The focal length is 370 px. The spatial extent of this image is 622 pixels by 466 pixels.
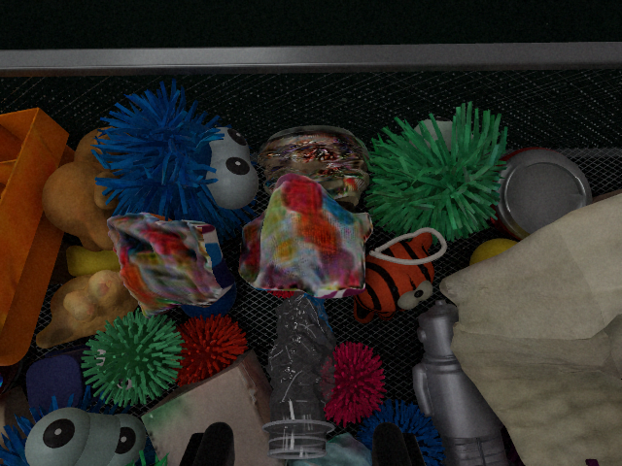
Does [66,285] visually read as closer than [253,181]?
No

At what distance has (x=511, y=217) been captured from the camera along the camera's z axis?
20.2 cm

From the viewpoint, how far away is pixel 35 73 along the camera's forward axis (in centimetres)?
16.8

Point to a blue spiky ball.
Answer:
(174, 165)

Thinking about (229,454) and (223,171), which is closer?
(229,454)

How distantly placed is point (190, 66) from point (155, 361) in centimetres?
13.4

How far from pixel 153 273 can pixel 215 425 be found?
70mm

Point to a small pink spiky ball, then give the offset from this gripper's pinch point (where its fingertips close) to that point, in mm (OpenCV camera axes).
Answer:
[352,368], offset (23, -1, 59)

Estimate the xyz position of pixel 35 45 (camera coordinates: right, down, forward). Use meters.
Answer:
(-0.186, -0.127, 0.248)

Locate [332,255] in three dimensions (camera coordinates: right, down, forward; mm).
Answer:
(9, 10, 158)

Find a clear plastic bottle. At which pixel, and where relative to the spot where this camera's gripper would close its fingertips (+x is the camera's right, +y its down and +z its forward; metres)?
(302, 370), offset (-0.001, -0.008, 0.038)

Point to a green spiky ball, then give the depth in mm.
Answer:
[425, 192], 176 mm

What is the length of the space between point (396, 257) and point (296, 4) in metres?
0.194

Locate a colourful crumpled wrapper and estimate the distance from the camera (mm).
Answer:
(178,274), 158 mm

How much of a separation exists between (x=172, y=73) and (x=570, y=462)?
24.1cm

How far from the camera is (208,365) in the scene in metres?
0.178

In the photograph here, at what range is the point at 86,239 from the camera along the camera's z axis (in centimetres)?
19.7

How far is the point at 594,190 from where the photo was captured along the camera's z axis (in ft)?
0.766

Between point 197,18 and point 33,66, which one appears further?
point 197,18

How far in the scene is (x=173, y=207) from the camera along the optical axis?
17.4cm

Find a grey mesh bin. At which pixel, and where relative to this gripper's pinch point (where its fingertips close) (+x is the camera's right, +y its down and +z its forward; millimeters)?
(289, 55), offset (-7, -148, 45)

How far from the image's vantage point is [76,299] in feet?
0.597

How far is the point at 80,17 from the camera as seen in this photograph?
0.251 metres
